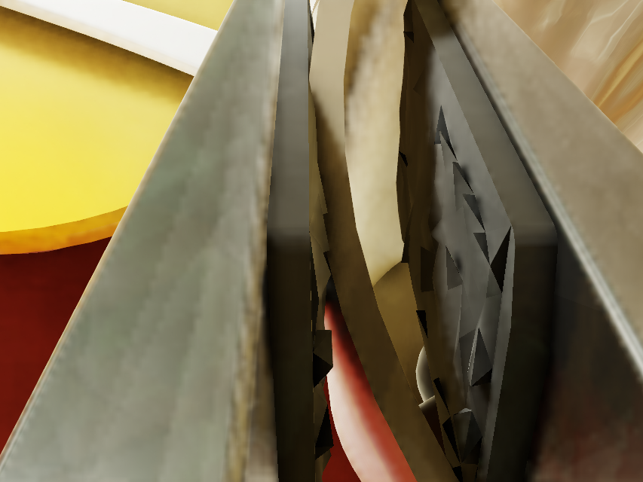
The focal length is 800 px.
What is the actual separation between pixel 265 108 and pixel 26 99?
0.396 ft

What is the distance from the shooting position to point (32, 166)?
0.149 metres

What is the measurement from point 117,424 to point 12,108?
0.141 metres

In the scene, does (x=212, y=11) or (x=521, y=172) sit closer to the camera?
(x=521, y=172)

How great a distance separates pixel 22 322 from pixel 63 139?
7.2 cm

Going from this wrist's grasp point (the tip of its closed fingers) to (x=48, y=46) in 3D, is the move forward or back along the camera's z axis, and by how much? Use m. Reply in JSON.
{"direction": "forward", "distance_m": 0.078}

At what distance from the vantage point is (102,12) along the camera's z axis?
0.153 meters

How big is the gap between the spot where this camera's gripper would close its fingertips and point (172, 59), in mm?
83

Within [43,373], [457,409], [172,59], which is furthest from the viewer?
[172,59]

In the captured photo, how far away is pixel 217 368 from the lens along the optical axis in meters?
0.027

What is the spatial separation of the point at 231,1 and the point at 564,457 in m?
0.145

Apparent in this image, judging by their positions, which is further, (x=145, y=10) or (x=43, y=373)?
(x=145, y=10)

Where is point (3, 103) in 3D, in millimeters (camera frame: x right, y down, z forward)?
(-61, -26, 152)

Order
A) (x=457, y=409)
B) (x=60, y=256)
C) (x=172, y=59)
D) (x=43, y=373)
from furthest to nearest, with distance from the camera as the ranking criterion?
(x=60, y=256) > (x=172, y=59) > (x=457, y=409) > (x=43, y=373)

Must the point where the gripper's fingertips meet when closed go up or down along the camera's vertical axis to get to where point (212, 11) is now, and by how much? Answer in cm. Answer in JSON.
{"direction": "up", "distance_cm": 3.4}

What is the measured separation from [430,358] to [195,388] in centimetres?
3.6

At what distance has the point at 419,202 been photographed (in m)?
0.064

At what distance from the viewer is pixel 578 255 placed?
0.033 m

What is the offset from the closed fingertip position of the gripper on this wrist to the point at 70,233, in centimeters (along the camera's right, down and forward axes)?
(-5.0, 1.2, 6.9)

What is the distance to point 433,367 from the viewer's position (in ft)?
0.194

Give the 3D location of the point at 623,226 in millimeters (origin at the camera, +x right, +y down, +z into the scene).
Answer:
(13, -1, 35)

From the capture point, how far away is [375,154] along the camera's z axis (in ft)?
0.350

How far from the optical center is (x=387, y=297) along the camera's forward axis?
0.604 feet

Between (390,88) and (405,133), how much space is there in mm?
20

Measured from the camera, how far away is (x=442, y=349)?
56 mm

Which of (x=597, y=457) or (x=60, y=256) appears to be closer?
(x=597, y=457)

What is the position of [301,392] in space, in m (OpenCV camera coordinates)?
(-0.001, 0.008, 0.040)
